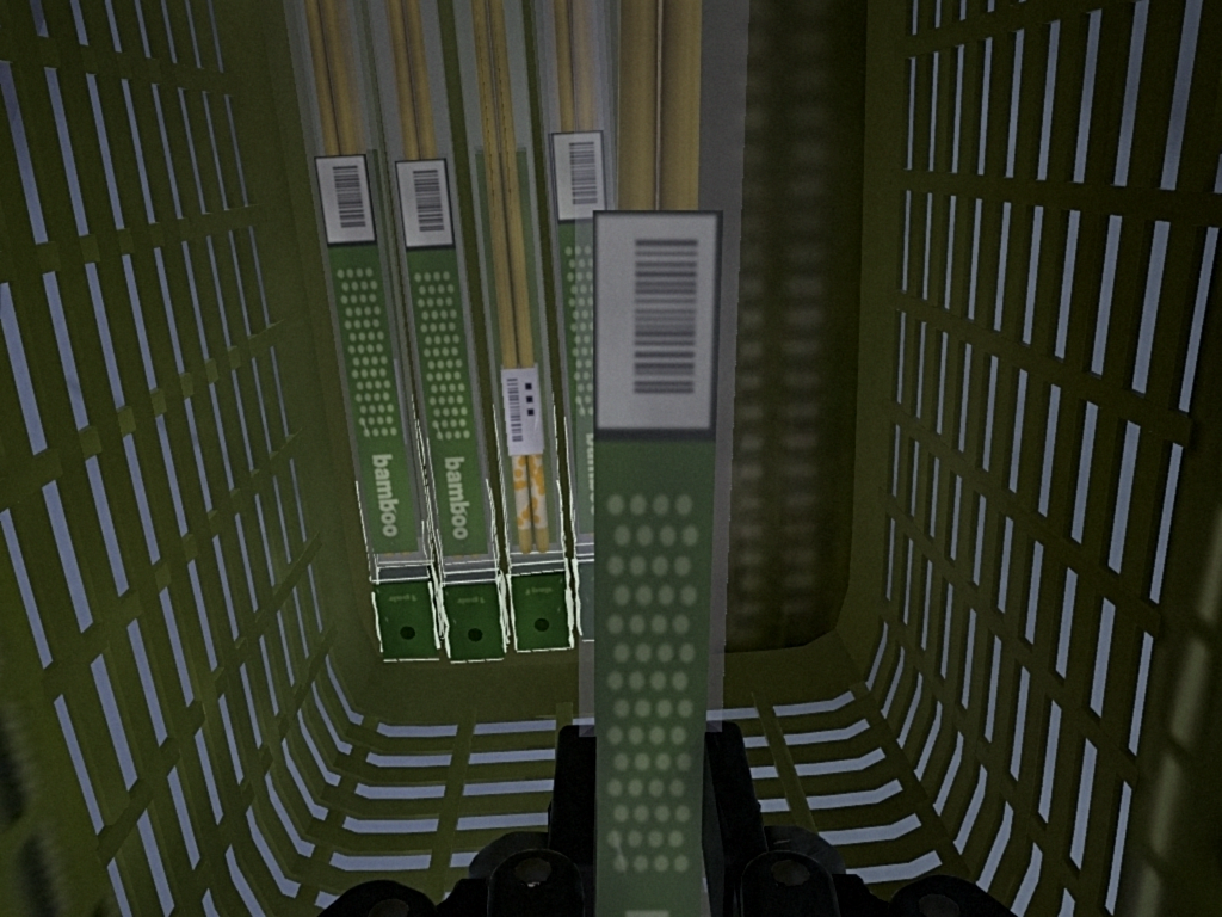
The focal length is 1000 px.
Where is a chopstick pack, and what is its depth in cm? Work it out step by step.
Pixel: (514, 252)
Edges: (485, 326), (546, 321)
Size in the image = sqrt((546 - 485)**2 + (326 - 321)**2) = 61 px
Actual size ~ 2.4 cm
Depth = focal length * actual size / size in the image = 1000 * 2.4 / 61 = 39.3 cm
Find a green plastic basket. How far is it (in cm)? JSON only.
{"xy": [851, 242], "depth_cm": 40.3}
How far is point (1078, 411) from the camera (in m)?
0.27
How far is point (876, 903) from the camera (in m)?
0.14
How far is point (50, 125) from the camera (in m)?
0.24
